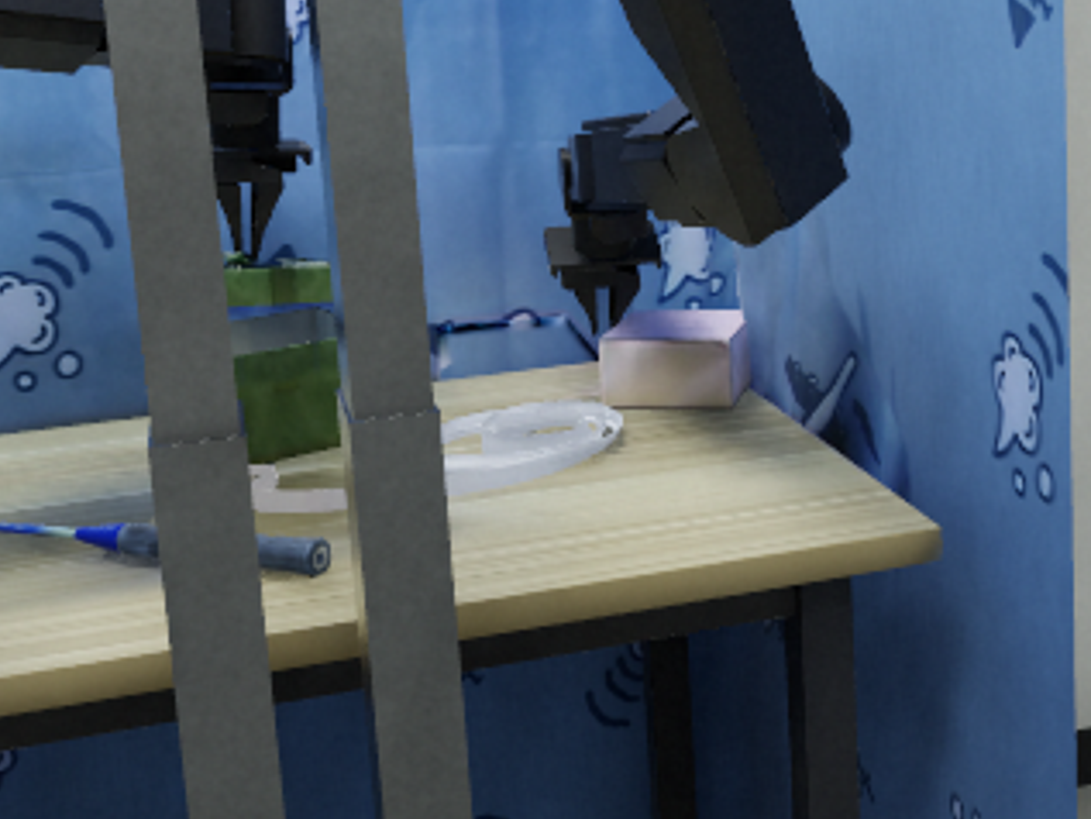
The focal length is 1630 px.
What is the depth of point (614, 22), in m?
1.63
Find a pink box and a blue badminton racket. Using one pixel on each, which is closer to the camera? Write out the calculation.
Pink box: pixel (641, 349), depth: about 147.1 cm
Blue badminton racket: pixel (142, 545), depth: about 113.3 cm
Depths: 113.3 < 147.1
Closer to the camera: blue badminton racket
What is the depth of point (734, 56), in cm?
106.4
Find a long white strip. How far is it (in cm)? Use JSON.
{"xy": [507, 449], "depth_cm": 134.8}
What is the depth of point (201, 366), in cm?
78.8
